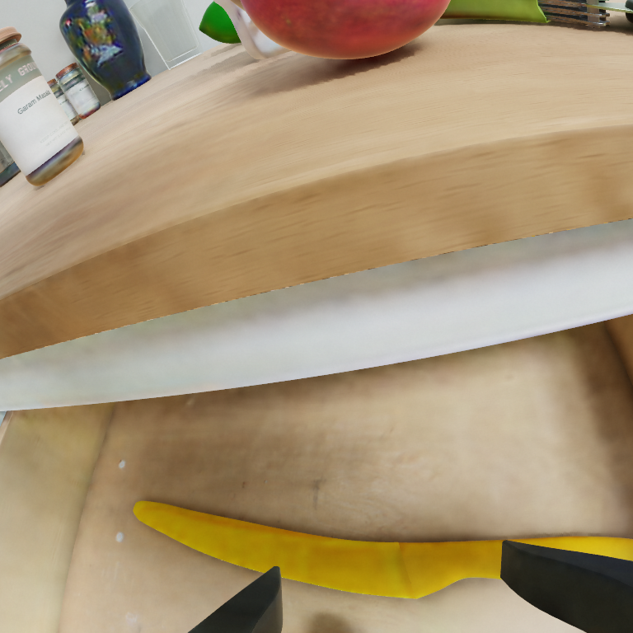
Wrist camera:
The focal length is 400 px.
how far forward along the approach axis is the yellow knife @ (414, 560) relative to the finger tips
6.4 centimetres.
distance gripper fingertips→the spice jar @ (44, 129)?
30.0 centimetres.
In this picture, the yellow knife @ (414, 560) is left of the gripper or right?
Right.
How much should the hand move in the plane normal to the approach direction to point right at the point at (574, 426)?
Right by 12.9 centimetres, up by 4.7 centimetres.
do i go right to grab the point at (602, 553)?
Yes.
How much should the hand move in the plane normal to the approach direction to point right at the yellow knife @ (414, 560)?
Right by 2.4 centimetres, down by 1.8 centimetres.
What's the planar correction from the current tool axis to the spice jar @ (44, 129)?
Left by 19.8 centimetres, up by 22.3 centimetres.
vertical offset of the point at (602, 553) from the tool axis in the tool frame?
Down by 1.7 centimetres.
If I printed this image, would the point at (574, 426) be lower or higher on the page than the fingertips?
Higher.
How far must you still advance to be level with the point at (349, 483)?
10.7 centimetres.
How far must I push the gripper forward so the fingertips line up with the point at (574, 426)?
6.7 centimetres.
